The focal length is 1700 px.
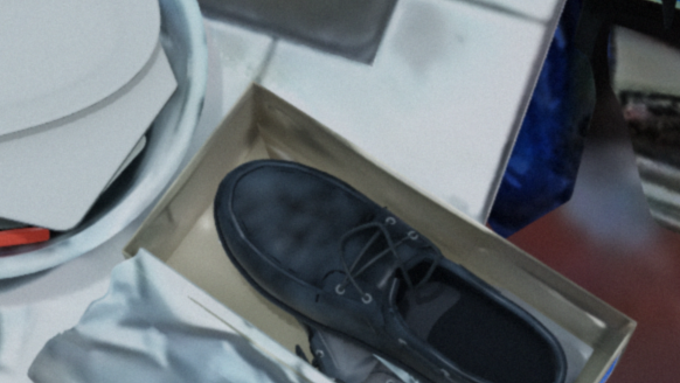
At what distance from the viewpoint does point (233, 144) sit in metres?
1.25

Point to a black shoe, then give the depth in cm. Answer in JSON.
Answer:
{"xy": [515, 361], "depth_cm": 117.2}

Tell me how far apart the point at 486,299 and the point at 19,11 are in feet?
1.36

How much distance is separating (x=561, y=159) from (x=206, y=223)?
2.066ft

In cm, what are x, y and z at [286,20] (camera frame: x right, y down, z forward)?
(-4.2, -13.5, 134.1)

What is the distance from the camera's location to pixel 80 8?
1.27m

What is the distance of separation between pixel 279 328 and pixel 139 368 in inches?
4.60

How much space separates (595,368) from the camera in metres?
1.24

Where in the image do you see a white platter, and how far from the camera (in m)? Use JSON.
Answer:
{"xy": [19, 58], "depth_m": 1.252}

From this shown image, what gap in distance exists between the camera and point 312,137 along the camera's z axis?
1.24 m

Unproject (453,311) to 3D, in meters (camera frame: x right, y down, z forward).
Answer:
(0.079, 0.083, 1.187)

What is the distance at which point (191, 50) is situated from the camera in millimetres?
1237

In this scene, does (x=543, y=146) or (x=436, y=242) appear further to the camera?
(x=543, y=146)

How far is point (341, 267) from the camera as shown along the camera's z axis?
1149 millimetres

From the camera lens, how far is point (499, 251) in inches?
47.03

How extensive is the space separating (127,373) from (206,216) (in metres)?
0.15

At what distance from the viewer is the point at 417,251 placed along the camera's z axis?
1.14m

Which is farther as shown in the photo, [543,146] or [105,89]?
[543,146]
